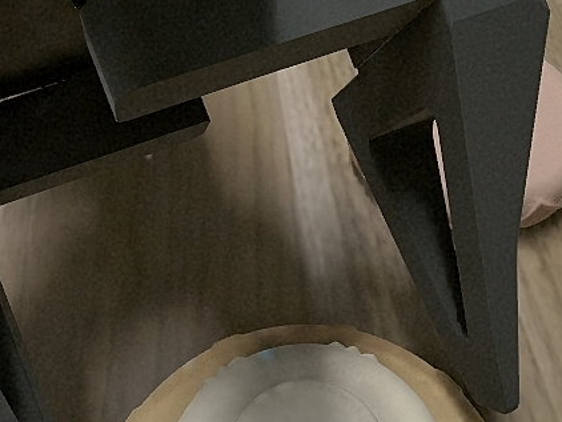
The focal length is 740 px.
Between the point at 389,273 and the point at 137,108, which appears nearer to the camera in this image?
the point at 137,108

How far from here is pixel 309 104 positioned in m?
0.246

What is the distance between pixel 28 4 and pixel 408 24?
0.062 m

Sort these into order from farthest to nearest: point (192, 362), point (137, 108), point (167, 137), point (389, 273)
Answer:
point (389, 273)
point (192, 362)
point (167, 137)
point (137, 108)

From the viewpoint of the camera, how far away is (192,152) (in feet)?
0.769

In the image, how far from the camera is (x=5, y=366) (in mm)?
141

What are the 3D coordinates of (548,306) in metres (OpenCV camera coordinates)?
(0.073, 0.026, 0.200)

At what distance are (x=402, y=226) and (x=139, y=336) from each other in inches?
3.19

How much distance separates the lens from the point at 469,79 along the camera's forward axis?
116 mm

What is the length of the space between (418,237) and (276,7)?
0.066 meters

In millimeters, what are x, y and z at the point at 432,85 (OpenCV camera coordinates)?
(26, -21, 124)

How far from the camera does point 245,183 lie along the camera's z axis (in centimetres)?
22.7

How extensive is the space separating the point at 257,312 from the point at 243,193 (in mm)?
40

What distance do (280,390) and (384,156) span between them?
0.063 meters

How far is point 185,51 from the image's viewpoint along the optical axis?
10.5 cm

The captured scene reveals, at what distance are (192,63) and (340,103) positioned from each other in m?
0.073

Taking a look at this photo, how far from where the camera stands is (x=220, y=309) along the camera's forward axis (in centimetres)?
20.2

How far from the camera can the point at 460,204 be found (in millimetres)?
128

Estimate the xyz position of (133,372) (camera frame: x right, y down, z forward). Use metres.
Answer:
(-0.038, 0.041, 0.192)

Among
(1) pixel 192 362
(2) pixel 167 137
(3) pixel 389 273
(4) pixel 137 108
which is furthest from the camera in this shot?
(3) pixel 389 273

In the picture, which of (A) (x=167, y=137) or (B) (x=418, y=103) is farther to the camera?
(A) (x=167, y=137)

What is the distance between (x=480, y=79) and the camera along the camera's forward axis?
4.59 inches

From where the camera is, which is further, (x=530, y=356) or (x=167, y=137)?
(x=530, y=356)
